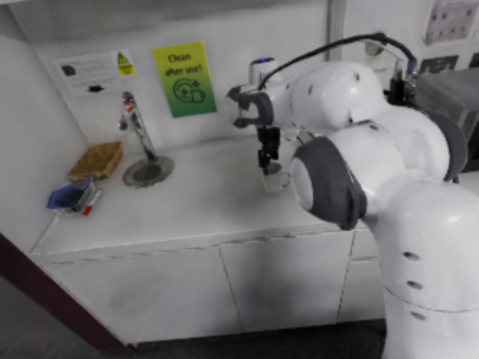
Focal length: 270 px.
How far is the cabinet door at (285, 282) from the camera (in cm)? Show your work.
Physical span: about 44.4 cm
Endpoints: (232, 288), (344, 276)
Span in pixels = sqrt((344 - 232)^2 + (288 - 276)^2) = 113 px
Depth = focal length * physical span / span in pixels = 270 * 44.4 / 113 = 106.1 cm
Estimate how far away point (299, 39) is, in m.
1.036
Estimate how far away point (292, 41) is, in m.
1.038
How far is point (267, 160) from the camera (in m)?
0.848
